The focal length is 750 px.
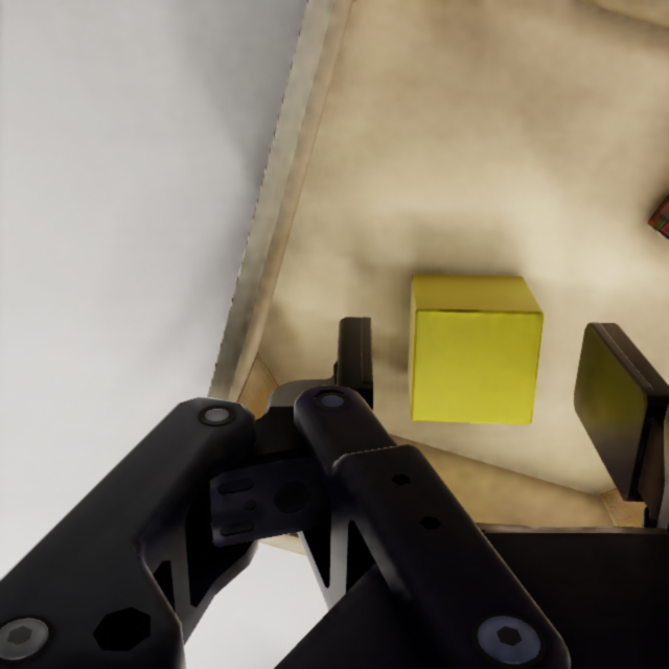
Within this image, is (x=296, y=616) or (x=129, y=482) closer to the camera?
(x=129, y=482)

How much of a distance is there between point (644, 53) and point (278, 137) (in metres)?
0.098

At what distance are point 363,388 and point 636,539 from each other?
0.051 meters

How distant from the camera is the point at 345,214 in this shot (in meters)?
0.195

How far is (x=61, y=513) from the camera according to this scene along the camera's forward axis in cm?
24.1

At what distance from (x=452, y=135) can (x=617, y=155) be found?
0.041 metres

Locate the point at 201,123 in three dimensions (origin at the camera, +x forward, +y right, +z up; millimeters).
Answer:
(193, -34, 54)

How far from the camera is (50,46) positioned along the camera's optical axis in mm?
188

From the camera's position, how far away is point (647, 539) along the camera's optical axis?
9.7 cm

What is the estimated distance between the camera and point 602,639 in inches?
3.17

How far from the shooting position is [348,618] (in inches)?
3.28

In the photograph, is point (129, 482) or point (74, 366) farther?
point (74, 366)

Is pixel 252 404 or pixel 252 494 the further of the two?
pixel 252 404

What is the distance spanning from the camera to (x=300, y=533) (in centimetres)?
12.8

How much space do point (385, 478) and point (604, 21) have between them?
13.3 centimetres

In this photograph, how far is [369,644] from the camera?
0.080 meters

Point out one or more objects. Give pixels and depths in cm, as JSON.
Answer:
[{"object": "yellow block", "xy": [479, 383], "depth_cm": 17.9}]

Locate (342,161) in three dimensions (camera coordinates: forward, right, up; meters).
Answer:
(0.190, 0.002, 0.044)
